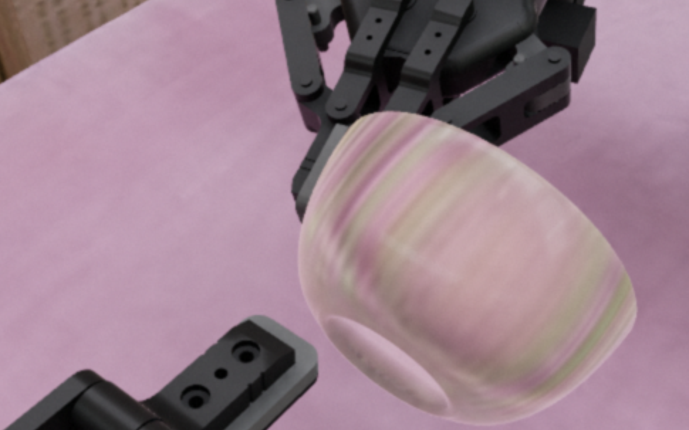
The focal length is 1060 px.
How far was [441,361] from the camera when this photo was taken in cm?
32.1

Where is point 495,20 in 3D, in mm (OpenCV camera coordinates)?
(58, -75, 410)

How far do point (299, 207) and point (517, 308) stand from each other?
10.2 cm

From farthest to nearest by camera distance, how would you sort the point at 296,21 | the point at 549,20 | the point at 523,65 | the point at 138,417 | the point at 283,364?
the point at 549,20 → the point at 296,21 → the point at 523,65 → the point at 283,364 → the point at 138,417

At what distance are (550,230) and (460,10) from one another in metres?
0.124

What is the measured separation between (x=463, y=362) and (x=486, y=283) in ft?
0.088

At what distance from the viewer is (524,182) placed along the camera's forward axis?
12.38 inches

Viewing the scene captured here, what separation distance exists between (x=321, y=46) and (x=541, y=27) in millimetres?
112

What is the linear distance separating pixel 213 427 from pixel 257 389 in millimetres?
14

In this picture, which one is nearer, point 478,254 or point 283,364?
point 283,364

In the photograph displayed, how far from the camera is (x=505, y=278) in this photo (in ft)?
1.018

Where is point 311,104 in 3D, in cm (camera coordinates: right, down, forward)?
(-1.2, -4.2, 40.9)

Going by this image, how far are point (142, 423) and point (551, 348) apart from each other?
157mm

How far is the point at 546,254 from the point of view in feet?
1.025

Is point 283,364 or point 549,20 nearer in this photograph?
point 283,364

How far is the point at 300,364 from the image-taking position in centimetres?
24.2

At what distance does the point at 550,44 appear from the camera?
0.484 meters

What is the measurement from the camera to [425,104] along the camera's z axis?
397 millimetres

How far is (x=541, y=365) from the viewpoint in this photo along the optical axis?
0.322 meters

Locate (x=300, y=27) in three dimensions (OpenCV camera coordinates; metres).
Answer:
(-0.017, -0.074, 0.425)

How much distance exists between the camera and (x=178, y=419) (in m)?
0.222

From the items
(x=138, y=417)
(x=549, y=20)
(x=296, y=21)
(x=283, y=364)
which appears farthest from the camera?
(x=549, y=20)

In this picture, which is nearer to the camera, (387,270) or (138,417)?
(138,417)
